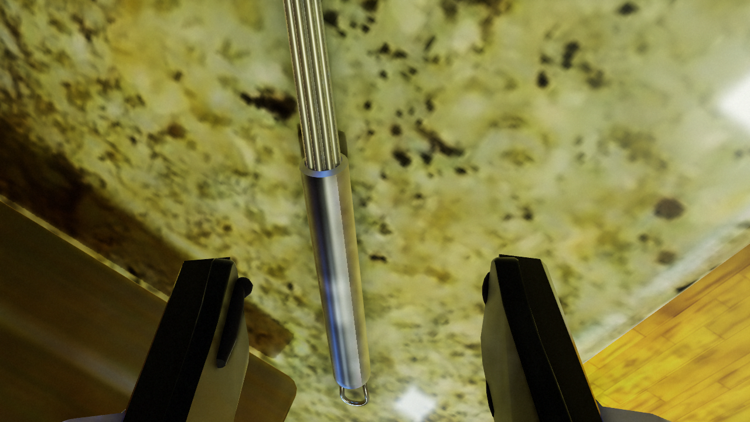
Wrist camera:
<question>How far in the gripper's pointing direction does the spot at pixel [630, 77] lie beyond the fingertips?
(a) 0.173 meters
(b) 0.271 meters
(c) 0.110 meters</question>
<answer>c</answer>
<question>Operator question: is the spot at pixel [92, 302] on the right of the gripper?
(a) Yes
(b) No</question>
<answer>b</answer>
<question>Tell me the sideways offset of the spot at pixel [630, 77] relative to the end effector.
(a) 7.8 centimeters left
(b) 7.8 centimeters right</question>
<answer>b</answer>
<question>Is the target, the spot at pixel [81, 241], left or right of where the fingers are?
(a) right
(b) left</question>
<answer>b</answer>
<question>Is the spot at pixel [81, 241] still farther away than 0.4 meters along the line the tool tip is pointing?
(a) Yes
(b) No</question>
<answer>b</answer>
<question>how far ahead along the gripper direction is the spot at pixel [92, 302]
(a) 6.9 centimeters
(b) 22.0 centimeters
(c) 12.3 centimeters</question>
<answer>c</answer>
